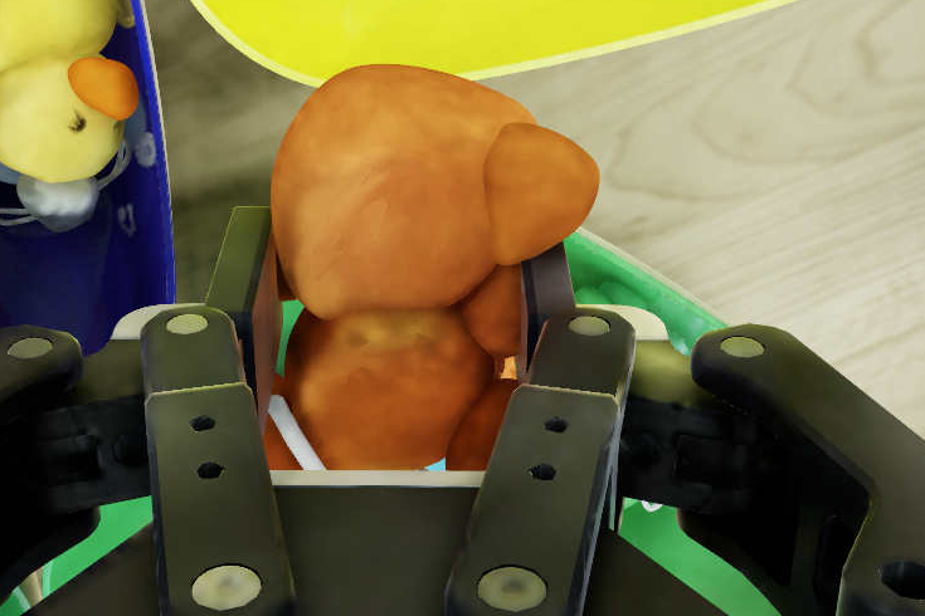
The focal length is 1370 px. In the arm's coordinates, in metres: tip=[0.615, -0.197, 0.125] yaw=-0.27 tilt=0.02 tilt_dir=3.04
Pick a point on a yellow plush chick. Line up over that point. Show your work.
Yellow plush chick: pixel (34, 67)
Spot straight below the gripper: (418, 52)
Offset right in the picture ≈ -0.095 m
Offset up in the picture ≈ -0.006 m
Picture right, in the arm's axes = (cos(yaw), sin(yaw)) = (cos(-0.27), sin(-0.27)) = (0.964, -0.267)
Picture up, in the arm's axes = (-sin(yaw), cos(yaw)) = (0.267, 0.964)
Move = offset right × picture right + offset up × picture up = -0.095 × (0.964, -0.267) + (-0.006) × (0.267, 0.964) = (-0.093, 0.020) m
New position = tip + move = (0.615, -0.197) + (-0.093, 0.020) = (0.522, -0.177) m
Length of the move = √((-0.093)² + 0.020²) = 0.095 m
Already lined up (within 0.02 m)? 0.095 ≥ 0.02, so no
